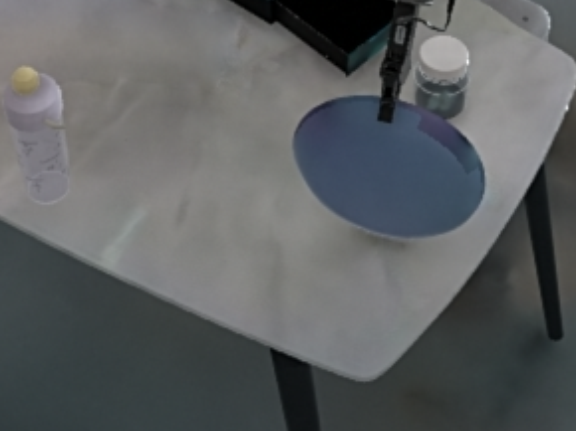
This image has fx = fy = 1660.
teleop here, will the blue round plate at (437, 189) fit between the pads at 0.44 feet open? No
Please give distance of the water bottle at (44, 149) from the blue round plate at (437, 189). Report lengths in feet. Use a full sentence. The direct distance between the water bottle at (44, 149) and the blue round plate at (437, 189) works out to 1.7 feet.
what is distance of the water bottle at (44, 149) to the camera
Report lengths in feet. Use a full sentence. The water bottle at (44, 149) appears at a camera distance of 7.1 feet.
